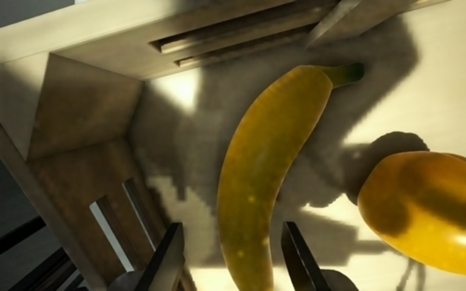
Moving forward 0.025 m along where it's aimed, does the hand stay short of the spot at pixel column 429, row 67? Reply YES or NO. NO
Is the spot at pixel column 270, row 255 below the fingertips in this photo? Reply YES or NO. YES
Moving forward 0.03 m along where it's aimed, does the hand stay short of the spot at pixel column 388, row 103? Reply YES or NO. NO
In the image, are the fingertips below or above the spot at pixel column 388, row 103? below
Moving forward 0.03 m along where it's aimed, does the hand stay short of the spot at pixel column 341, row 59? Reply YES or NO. NO
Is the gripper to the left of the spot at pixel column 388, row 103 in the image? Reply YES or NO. YES
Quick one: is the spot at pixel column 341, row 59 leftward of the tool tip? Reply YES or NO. NO
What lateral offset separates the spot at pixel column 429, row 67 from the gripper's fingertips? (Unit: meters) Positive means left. -0.117
